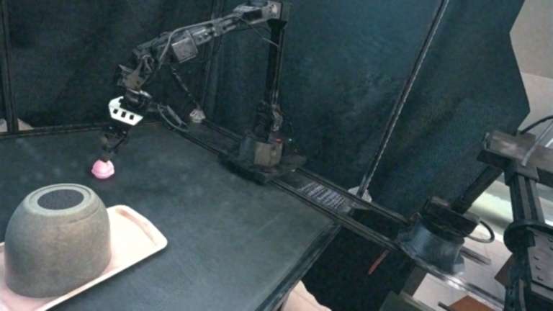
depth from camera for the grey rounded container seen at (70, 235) It's about 0.332 meters away.
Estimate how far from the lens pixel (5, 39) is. I'd say 0.577 meters.
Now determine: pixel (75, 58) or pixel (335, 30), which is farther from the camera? Pixel (335, 30) is deeper.
